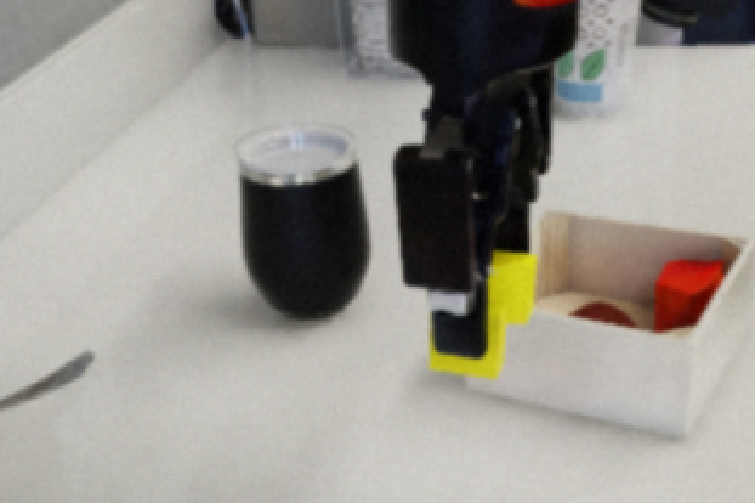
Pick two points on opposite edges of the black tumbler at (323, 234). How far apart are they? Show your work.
Real size ≈ 8.4 cm
Endpoints: (243, 246), (368, 228)
Apparent size = √((368 − 243)² + (246 − 228)²) = 126 px
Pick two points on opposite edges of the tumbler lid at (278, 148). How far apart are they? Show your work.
Real size ≈ 8.2 cm
Endpoints: (233, 148), (354, 148)
Apparent size = 354 − 233 = 121 px
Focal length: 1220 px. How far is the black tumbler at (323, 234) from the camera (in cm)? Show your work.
Distance = focal length × real size / apparent size = 1220 × 8.4 / 126 = 81.3 cm
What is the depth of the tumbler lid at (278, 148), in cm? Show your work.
Distance = focal length × real size / apparent size = 1220 × 8.2 / 121 = 82.7 cm
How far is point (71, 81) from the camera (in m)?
1.106
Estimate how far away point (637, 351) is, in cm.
65.9
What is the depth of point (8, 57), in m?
1.036
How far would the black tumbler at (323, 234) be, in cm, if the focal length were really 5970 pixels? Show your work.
Distance = focal length × real size / apparent size = 5970 × 8.4 / 126 = 398.0 cm
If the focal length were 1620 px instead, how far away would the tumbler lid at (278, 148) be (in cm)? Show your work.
Distance = focal length × real size / apparent size = 1620 × 8.2 / 121 = 109.8 cm
